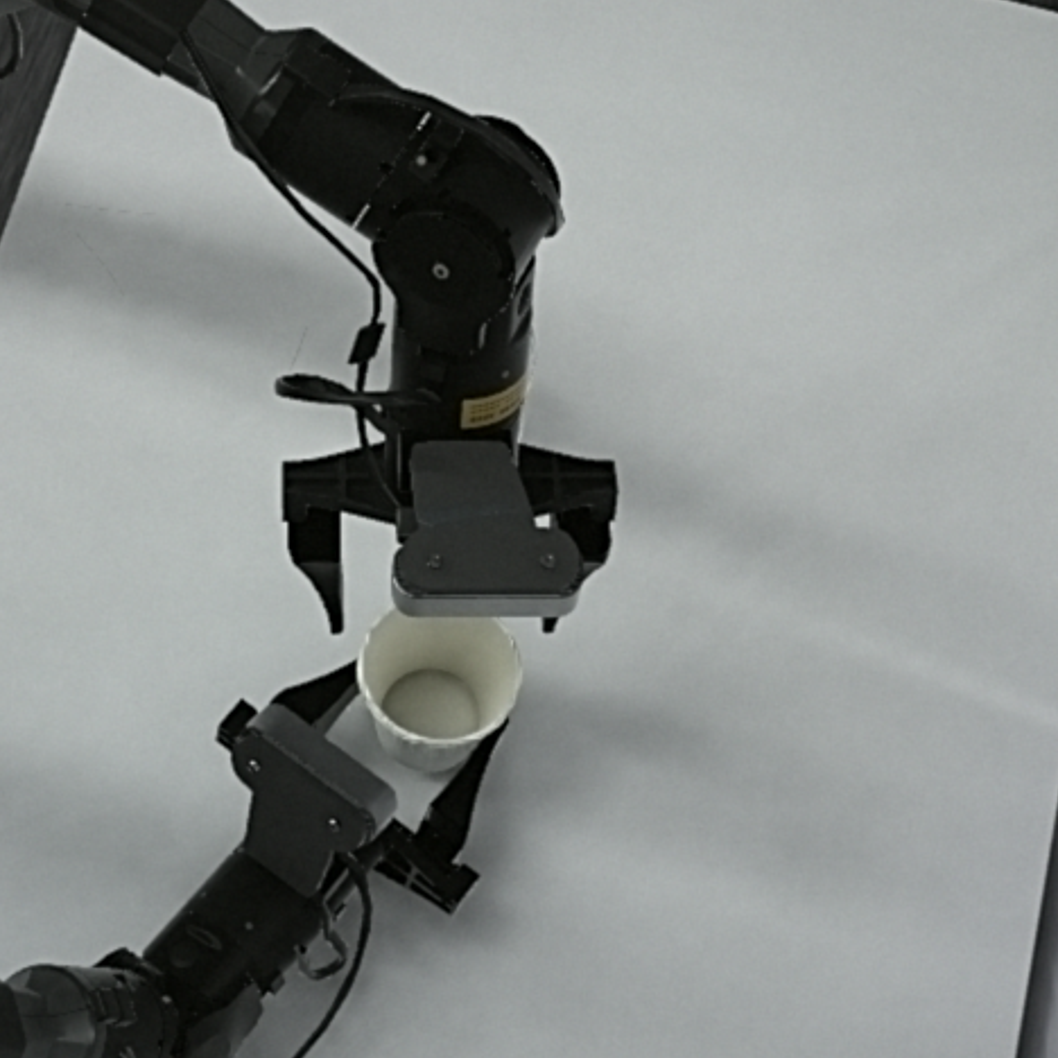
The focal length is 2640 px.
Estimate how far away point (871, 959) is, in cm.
130.4
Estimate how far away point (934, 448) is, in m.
1.414
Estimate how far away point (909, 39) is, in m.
1.513
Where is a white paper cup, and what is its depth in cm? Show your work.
Pixel: (426, 690)
Edge pixels: (359, 667), (519, 688)
Size in the image = sqrt((519 - 359)^2 + (688 - 667)^2) = 161 px
Physical size ≈ 7.7 cm
Distance = focal length * physical size / size in the image = 2640 * 7.7 / 161 = 126.3 cm
